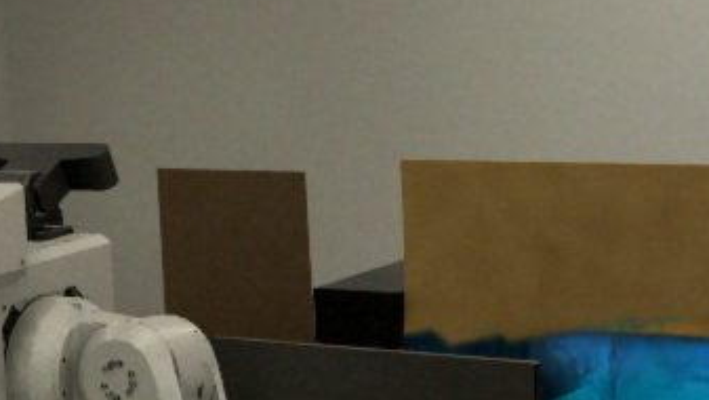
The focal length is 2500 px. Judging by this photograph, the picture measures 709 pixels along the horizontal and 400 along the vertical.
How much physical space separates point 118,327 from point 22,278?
12.9 centimetres

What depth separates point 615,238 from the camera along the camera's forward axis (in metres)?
3.208

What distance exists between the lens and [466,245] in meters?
3.320

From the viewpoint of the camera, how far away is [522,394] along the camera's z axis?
3.082m

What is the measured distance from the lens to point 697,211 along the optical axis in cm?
314.4

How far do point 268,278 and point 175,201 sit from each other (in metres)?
0.183

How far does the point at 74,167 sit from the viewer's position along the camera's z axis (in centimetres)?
275.1

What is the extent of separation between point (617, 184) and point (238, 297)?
60.1 cm

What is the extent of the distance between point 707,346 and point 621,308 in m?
0.123

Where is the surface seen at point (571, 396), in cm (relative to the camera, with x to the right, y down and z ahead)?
(28.2, 25.6, 328.6)

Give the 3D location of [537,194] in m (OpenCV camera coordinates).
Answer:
(0.236, -0.007, 3.253)

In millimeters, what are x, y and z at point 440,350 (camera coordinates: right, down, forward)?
(115, 201, 3362)

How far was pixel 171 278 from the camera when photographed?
3552 millimetres

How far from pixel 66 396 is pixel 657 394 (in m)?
0.937

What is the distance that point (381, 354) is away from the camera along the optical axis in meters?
3.184

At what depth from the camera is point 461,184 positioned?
3.307 metres

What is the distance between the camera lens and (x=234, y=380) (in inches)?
130.34
